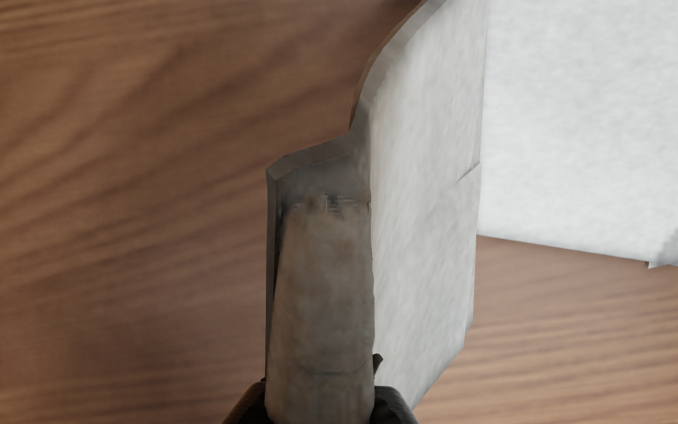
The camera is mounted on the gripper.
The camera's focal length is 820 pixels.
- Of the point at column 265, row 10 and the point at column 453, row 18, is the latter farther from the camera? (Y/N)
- N
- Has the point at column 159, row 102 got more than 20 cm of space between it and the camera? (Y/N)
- Y
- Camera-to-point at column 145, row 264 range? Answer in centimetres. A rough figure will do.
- 30 cm
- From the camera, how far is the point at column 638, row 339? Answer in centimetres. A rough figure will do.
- 31 cm
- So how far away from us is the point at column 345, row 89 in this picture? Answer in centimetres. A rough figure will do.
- 27 cm
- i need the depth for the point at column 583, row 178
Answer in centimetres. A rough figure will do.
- 28 cm
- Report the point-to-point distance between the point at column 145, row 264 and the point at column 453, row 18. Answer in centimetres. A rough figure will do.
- 19 cm
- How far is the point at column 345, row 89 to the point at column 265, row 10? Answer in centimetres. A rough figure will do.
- 4 cm
